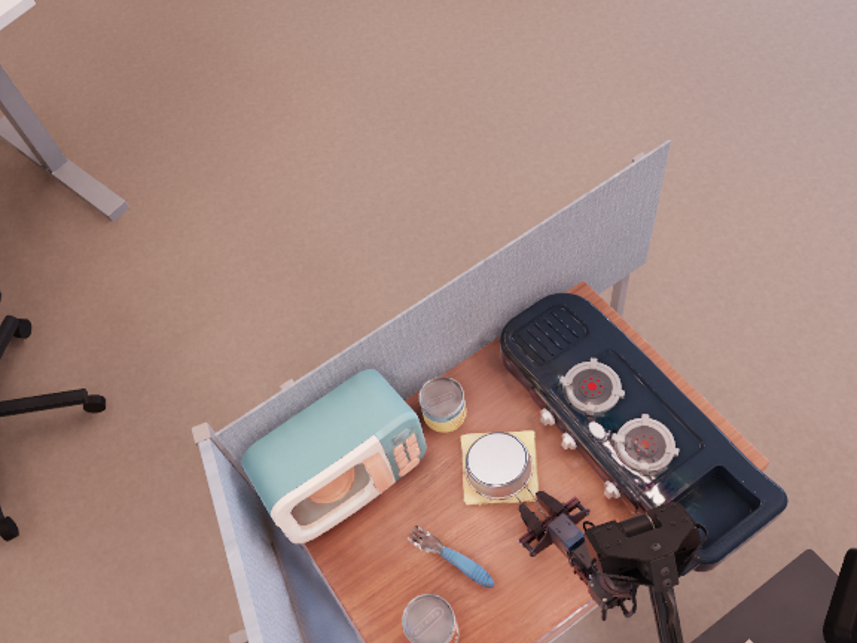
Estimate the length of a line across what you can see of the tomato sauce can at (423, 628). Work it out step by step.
Physical size ≈ 6.5 cm
Edges: (404, 635), (455, 618)
Apparent size = √((455 - 404)² + (635 - 618)²) = 54 px
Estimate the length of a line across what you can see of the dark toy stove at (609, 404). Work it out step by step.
Physical size ≈ 44.9 cm
Edges: (520, 312), (744, 544)
Apparent size = √((744 - 520)² + (544 - 312)²) = 322 px
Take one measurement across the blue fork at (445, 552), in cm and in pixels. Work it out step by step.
Physical size ≈ 13.4 cm
Edges: (411, 532), (493, 582)
Apparent size = √((493 - 411)² + (582 - 532)²) = 96 px
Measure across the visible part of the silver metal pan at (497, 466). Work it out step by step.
Physical size ≈ 9.3 cm
Edges: (465, 463), (532, 469)
Apparent size = √((532 - 465)² + (469 - 463)²) = 67 px
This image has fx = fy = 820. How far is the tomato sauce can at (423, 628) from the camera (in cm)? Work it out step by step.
Depth = focal length × physical size / apparent size = 820 × 6.5 / 54 = 98.7 cm
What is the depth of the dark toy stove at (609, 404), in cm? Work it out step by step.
Depth = focal length × physical size / apparent size = 820 × 44.9 / 322 = 114.3 cm
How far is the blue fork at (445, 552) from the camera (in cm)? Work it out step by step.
Depth = focal length × physical size / apparent size = 820 × 13.4 / 96 = 114.5 cm
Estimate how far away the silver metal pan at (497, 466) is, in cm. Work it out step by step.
Depth = focal length × physical size / apparent size = 820 × 9.3 / 67 = 113.8 cm
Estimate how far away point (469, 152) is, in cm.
244.7
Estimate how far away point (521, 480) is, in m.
1.134
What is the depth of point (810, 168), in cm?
226.2
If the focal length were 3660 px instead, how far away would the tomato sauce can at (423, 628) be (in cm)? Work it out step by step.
Depth = focal length × physical size / apparent size = 3660 × 6.5 / 54 = 440.6 cm
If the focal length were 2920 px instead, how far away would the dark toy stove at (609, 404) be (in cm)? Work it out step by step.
Depth = focal length × physical size / apparent size = 2920 × 44.9 / 322 = 407.2 cm
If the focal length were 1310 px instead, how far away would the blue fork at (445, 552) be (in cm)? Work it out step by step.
Depth = focal length × physical size / apparent size = 1310 × 13.4 / 96 = 182.9 cm
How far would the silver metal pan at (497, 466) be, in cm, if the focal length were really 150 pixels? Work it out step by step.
Depth = focal length × physical size / apparent size = 150 × 9.3 / 67 = 20.8 cm
